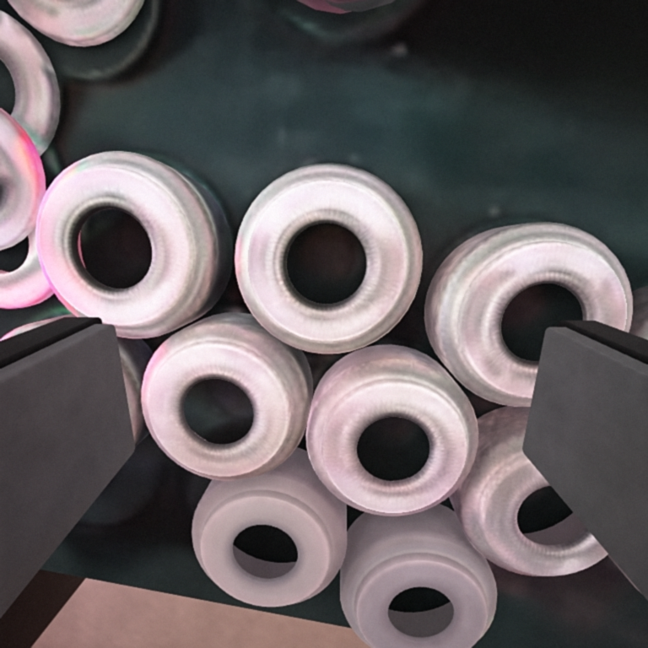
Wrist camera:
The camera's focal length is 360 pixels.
How far does the camera sit from the sleeve at (553, 256) (centimeters)?
=> Around 11.8 cm
Quick one: depth of the washer at (24, 46) (centimeters)?
=> Around 13.4 cm
what is distance of the spot at (286, 526) to the camera
[centimeters]
=> Around 14.5 cm
please estimate depth for the spot at (522, 549)
[centimeters]
=> Around 14.1 cm
depth of the spot at (1, 187)
[centimeters]
=> Around 13.9 cm
